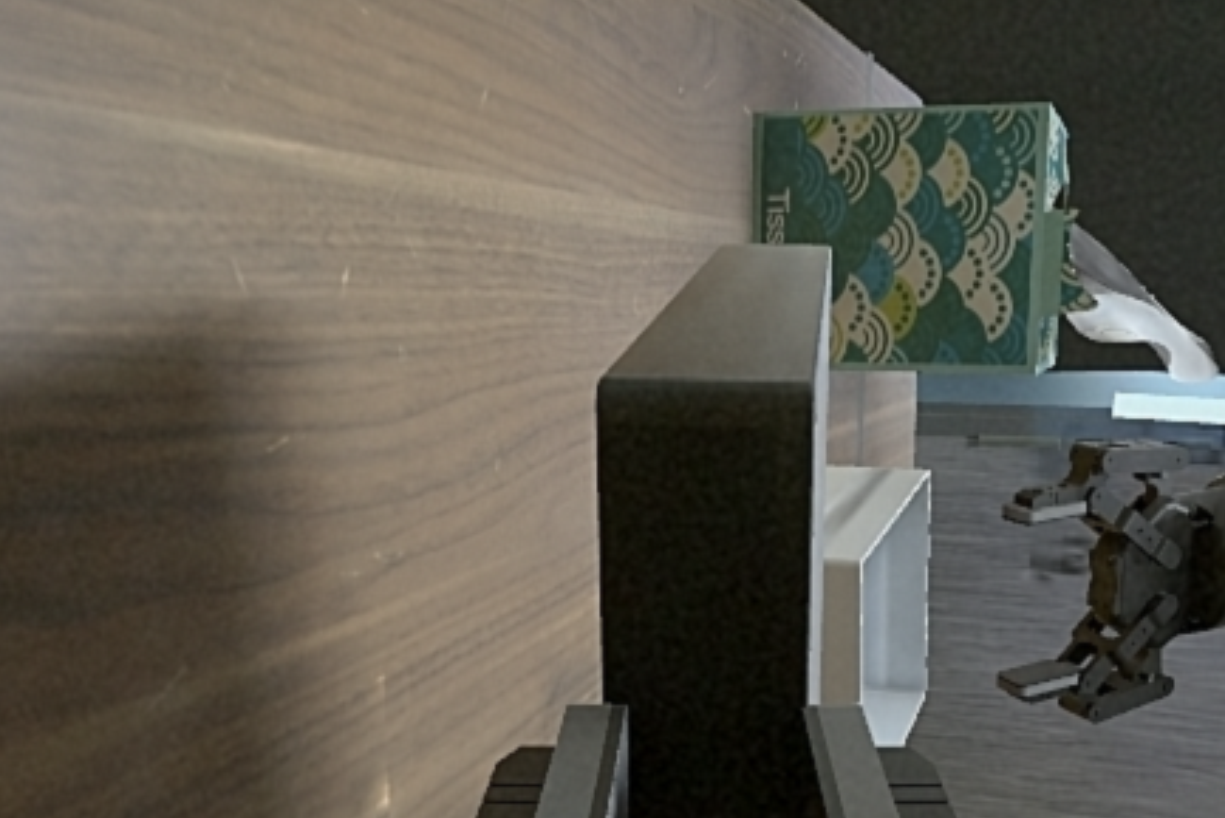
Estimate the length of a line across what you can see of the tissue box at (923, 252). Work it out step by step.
Actual size ≈ 11.2 cm
Edge pixels: (919, 108), (928, 373)
Size in the image = √((928 - 919)² + (373 - 108)²) = 265 px
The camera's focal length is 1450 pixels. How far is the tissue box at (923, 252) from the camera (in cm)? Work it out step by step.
Distance from the camera = focal length · actual size / size in the image = 1450 · 11.2 / 265 = 61.3 cm
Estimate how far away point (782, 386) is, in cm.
15.1
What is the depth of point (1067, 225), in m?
0.61
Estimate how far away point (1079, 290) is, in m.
0.61
